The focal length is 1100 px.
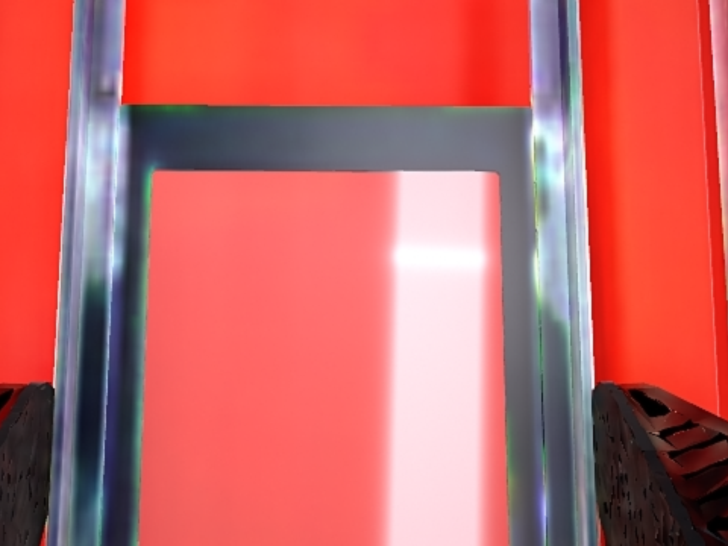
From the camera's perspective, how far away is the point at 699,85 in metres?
0.15

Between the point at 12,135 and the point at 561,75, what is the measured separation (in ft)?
0.24

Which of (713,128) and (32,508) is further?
(713,128)

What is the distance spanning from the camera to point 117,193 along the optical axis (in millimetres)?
119

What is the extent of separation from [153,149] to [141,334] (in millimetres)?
20

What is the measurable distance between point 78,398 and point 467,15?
0.280 ft

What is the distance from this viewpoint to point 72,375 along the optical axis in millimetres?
113

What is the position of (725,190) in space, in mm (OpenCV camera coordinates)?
(52, -12, 158)

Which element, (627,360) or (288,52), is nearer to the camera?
(627,360)

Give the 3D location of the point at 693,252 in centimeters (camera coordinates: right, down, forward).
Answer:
(4.3, -0.3, 14.3)

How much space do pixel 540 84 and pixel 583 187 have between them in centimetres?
1.4

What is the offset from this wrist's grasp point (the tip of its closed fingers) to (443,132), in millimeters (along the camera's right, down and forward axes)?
(13, -27, 4)

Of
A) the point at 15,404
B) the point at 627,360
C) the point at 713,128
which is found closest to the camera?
the point at 15,404

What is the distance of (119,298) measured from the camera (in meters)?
0.12

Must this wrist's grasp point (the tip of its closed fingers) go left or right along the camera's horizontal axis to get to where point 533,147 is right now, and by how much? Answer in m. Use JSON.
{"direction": "right", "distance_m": 0.023}

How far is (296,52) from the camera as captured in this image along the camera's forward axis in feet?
0.54

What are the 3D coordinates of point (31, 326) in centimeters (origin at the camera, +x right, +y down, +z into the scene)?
(-4.3, 0.7, 14.1)

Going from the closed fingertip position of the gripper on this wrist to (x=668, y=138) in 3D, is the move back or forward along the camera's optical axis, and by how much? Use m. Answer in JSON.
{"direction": "forward", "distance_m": 0.029}

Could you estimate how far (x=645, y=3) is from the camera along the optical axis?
0.15 metres

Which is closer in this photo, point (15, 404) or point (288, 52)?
point (15, 404)

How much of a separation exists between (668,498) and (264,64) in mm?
97

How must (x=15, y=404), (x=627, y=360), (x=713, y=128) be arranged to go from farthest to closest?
(x=713, y=128)
(x=627, y=360)
(x=15, y=404)

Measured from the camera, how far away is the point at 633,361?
0.14 meters

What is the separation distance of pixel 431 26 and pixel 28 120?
0.197 feet

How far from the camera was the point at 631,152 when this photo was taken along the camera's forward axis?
5.73 inches

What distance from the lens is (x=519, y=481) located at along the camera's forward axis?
114 millimetres

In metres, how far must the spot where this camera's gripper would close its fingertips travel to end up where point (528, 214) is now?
0.03
